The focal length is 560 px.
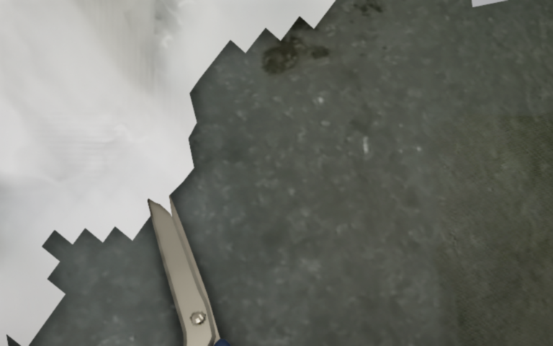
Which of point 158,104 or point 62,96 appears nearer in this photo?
point 62,96

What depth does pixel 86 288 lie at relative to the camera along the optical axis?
0.263m

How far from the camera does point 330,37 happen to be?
1.065 ft

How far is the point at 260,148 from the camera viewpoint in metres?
0.294

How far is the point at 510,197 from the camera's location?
11.11 inches

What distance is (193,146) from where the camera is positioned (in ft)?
0.967

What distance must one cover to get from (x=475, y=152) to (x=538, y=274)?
0.223ft

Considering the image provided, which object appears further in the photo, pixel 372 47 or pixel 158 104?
pixel 372 47

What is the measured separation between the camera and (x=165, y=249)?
0.866ft

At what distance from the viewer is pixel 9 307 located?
0.839 ft

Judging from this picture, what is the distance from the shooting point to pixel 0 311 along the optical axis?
10.04 inches

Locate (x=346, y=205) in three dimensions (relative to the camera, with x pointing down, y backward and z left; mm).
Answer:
(16, -281, -35)

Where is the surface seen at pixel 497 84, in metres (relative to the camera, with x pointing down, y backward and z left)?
(-0.049, -0.311, -0.122)

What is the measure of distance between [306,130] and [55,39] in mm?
130

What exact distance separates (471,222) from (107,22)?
8.15 inches

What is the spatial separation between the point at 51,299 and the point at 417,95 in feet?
0.694

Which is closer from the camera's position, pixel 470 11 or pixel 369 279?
pixel 369 279
